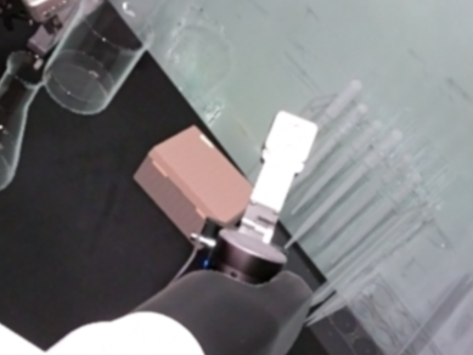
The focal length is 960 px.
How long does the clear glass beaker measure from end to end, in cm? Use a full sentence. At its longest, the clear glass beaker measures roughly 14.5 cm.
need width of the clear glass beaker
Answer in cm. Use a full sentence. The real-world width of the clear glass beaker is close to 8.6 cm.
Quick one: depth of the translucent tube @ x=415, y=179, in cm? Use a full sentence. The camera sees the translucent tube @ x=415, y=179 at a depth of 94.7 cm.
